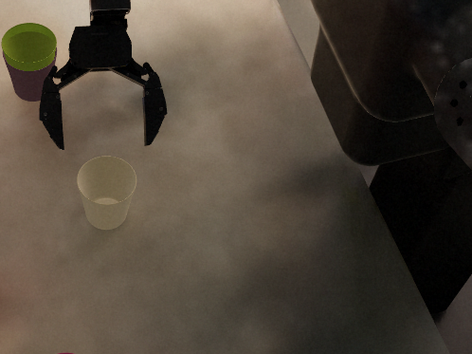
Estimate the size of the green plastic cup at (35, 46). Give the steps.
Actual span ≈ 7.9 cm
Endpoints: (1, 46), (55, 46)
Apparent span = 55 - 1 = 54 px
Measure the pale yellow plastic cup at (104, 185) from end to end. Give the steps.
Actual span ≈ 10.0 cm
Endpoints: (92, 224), (114, 156)
Apparent span = sqrt((114 - 92)^2 + (224 - 156)^2) = 71 px
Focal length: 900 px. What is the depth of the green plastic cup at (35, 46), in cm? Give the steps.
Depth = focal length * actual span / apparent span = 900 * 7.9 / 54 = 131.7 cm
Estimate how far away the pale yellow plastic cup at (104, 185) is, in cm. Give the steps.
Depth = focal length * actual span / apparent span = 900 * 10.0 / 71 = 126.8 cm
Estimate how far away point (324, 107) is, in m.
1.155
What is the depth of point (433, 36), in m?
0.833
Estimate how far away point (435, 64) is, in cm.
83.1
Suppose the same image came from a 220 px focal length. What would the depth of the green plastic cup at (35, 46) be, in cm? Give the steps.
Depth = focal length * actual span / apparent span = 220 * 7.9 / 54 = 32.2 cm
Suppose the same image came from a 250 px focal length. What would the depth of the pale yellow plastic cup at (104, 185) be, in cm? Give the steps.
Depth = focal length * actual span / apparent span = 250 * 10.0 / 71 = 35.2 cm
